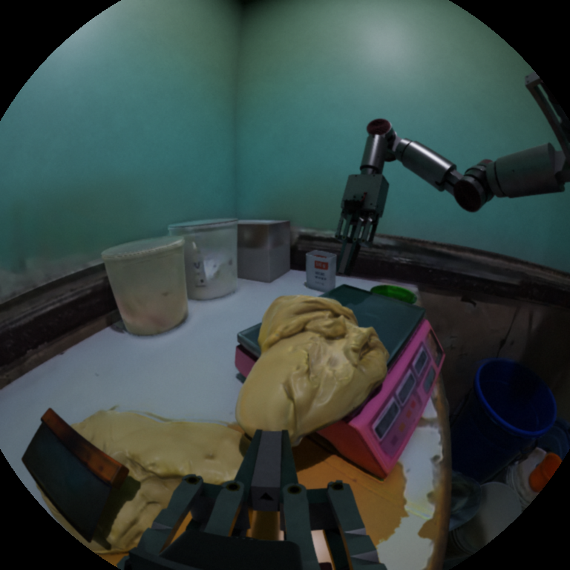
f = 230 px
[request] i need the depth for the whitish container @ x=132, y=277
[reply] Its depth is about 46.8 cm.
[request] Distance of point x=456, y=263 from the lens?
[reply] I'd estimate 76.6 cm.
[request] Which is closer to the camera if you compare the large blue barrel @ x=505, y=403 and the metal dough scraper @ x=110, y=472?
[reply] I'd say the metal dough scraper.
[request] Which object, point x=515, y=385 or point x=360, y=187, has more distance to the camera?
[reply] Looks like point x=515, y=385.
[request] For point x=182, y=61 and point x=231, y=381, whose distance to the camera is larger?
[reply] That would be point x=182, y=61.
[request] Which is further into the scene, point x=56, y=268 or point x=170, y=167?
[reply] Point x=170, y=167.
